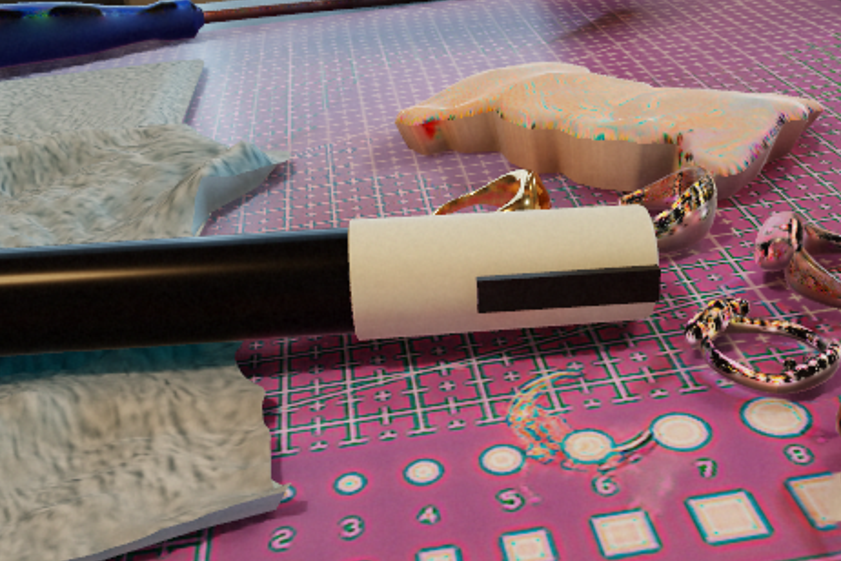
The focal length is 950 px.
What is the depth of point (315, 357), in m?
0.156
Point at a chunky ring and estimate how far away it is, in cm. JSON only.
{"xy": [678, 188], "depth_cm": 18.2}
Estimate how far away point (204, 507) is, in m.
0.122
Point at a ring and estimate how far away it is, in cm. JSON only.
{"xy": [727, 321], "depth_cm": 14.5}
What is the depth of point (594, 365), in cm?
14.7
